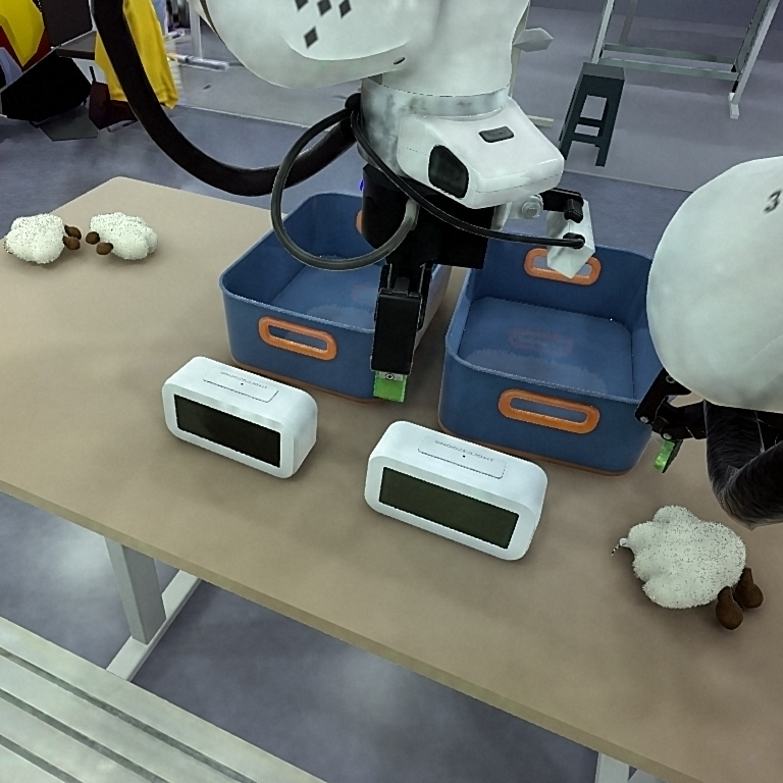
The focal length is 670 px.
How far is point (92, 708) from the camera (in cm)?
58.4
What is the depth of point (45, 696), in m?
0.59
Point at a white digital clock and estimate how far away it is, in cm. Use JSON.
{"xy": [282, 436], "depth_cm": 56.3}
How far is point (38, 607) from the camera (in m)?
1.48
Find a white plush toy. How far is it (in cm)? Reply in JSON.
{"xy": [139, 241], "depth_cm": 87.6}
